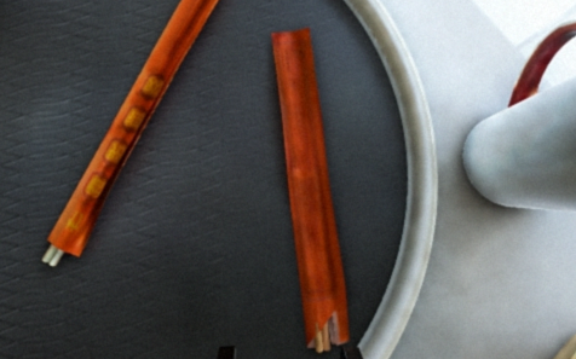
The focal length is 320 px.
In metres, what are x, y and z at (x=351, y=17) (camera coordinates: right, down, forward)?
(0.047, -0.124, 0.240)

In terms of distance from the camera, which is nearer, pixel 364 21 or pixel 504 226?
pixel 364 21

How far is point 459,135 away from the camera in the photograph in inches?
10.44

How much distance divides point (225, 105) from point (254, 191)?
2.59 inches

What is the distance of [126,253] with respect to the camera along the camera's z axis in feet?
0.699

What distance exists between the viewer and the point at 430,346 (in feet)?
0.825

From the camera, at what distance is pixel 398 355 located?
24.9 centimetres

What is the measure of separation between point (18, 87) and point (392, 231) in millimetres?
286

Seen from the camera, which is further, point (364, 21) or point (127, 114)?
point (364, 21)

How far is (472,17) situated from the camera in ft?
0.898

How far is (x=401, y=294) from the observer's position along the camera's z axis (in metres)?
0.218

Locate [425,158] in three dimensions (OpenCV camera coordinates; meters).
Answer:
(0.092, -0.015, 0.224)

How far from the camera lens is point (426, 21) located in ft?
0.886

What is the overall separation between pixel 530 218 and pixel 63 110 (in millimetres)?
361

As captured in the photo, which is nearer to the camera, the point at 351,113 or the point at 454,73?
the point at 351,113

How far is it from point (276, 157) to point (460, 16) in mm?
201

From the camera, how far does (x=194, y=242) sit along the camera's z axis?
0.714ft

